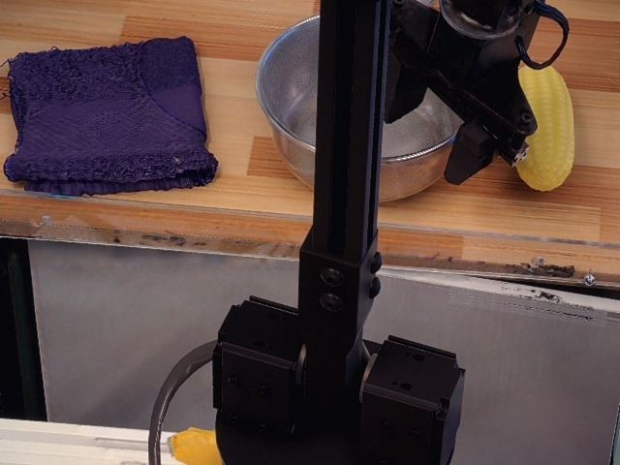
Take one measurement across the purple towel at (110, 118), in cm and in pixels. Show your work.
Real size: about 9.8 cm
Edges: (15, 127), (202, 111)
Apparent size = sqrt((202 - 15)^2 + (127 - 111)^2) = 188 px
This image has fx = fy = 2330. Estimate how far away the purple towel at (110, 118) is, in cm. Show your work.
Distance = focal length * real size / apparent size = 2330 * 9.8 / 188 = 121.5 cm
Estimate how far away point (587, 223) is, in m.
1.185
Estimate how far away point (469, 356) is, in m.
1.200
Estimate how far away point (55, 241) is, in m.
1.210
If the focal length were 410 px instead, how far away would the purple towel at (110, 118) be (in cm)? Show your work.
Distance = focal length * real size / apparent size = 410 * 9.8 / 188 = 21.4 cm
